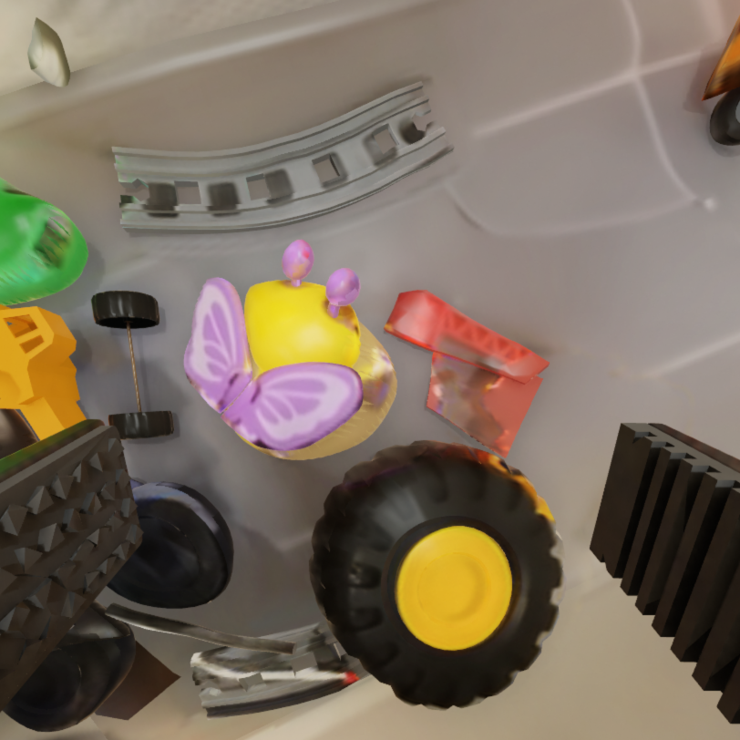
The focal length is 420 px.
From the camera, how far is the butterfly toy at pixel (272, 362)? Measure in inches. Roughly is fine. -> 5 in
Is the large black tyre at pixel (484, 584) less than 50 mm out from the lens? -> no
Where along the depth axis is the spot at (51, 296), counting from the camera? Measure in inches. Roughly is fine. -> 6 in
